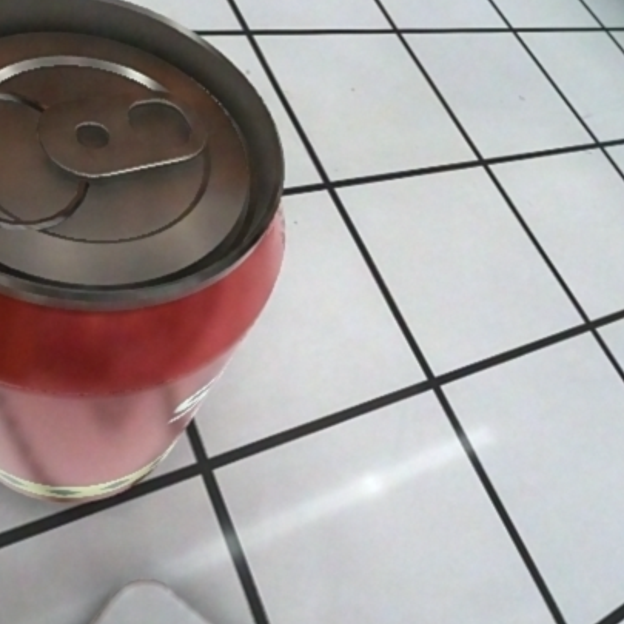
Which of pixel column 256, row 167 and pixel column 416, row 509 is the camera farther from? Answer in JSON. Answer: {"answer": "pixel column 416, row 509"}
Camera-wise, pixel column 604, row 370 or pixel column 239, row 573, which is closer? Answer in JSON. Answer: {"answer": "pixel column 239, row 573"}
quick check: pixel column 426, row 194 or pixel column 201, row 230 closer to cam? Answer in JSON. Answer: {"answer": "pixel column 201, row 230"}
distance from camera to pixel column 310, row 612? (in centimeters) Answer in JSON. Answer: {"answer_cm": 16.0}
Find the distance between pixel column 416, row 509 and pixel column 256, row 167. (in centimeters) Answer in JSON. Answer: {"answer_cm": 14.8}
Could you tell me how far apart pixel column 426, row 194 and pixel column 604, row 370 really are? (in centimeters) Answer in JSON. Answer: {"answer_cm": 11.4}
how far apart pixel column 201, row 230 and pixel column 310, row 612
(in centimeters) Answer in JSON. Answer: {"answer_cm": 13.6}
